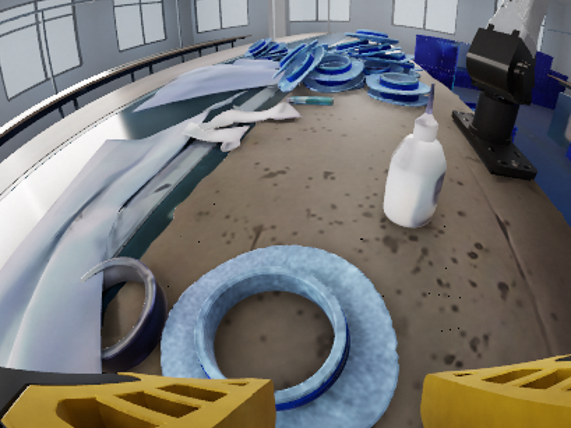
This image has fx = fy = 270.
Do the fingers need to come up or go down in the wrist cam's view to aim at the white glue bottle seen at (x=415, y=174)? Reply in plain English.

Should be up.

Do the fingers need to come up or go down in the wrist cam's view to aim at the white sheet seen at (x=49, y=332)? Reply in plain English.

Should be down.

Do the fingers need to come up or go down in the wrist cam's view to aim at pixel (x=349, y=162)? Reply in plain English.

Should be up.

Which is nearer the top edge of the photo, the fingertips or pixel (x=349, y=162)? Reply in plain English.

Pixel (x=349, y=162) is nearer the top of the photo than the fingertips.

